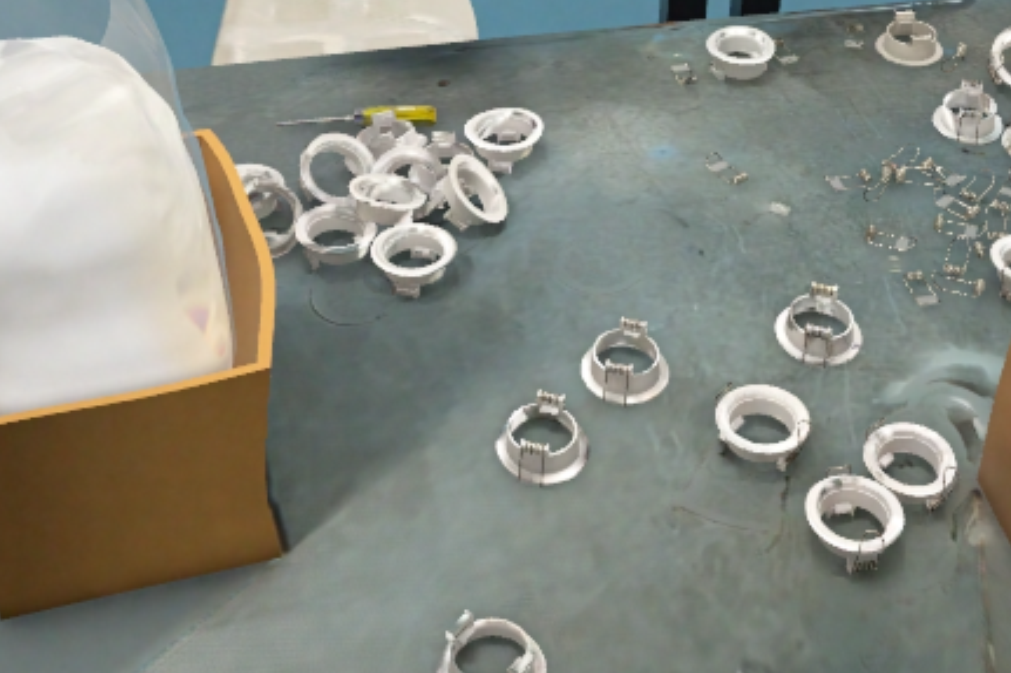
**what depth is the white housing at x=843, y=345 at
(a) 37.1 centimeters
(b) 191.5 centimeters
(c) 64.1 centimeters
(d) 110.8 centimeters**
d

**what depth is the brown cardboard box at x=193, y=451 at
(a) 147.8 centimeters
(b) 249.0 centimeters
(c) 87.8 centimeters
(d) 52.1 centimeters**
c

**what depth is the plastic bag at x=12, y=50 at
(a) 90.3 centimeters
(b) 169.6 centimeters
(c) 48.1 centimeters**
a

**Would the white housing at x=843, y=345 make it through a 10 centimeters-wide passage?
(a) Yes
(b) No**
a

